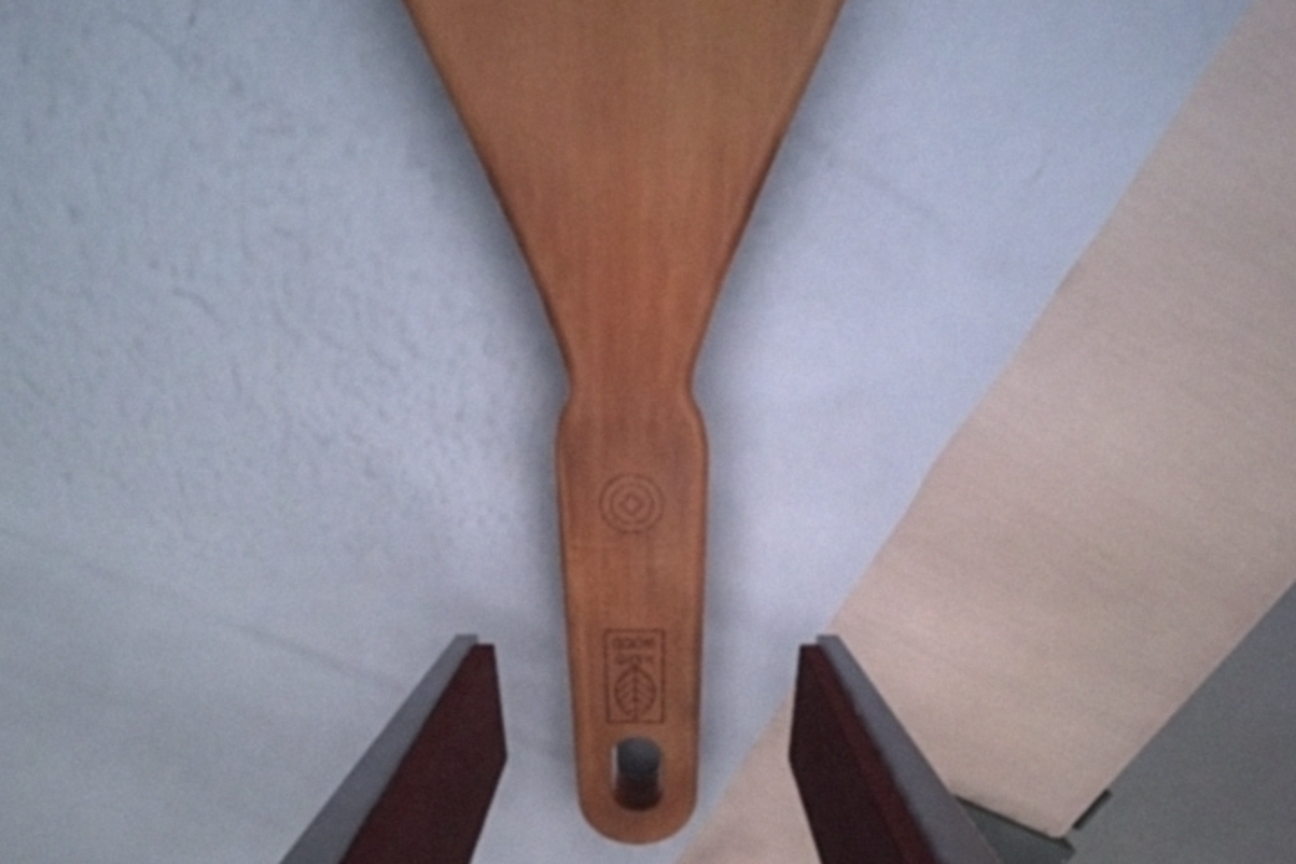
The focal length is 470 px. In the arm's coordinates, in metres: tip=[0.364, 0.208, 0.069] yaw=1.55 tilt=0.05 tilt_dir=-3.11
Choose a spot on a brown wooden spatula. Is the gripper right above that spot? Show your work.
Brown wooden spatula: at (548, 91)
Where the gripper would land: (648, 668)
Error right in the image ≈ -0.013 m
Error up in the image ≈ 0.087 m
Image right, in the arm's axes = (cos(yaw), sin(yaw)) = (cos(1.55), sin(1.55)) = (0.021, 1.000)
Image up, in the arm's axes = (-sin(yaw), cos(yaw)) = (-1.000, 0.021)
Move = error right · image right + error up · image up = -0.013 · (0.021, 1.000) + 0.087 · (-1.000, 0.021) = (-0.087, -0.011) m
Goal = tip + move = (0.364, 0.208) + (-0.087, -0.011) = (0.277, 0.197) m
Length of the move = √((-0.087)² + (-0.011)²) = 0.088 m
Lined up (within 0.02 m)? 0.088 ≥ 0.02, so no
